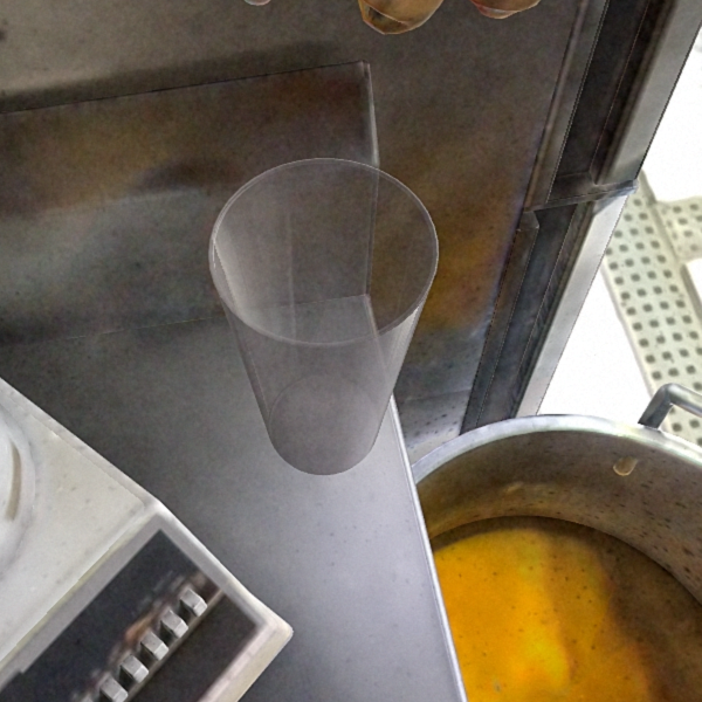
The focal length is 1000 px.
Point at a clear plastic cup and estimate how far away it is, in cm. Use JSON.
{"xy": [352, 263], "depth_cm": 46.8}
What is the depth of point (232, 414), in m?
0.546
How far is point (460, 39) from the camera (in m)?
0.479
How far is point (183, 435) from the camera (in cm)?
54.2
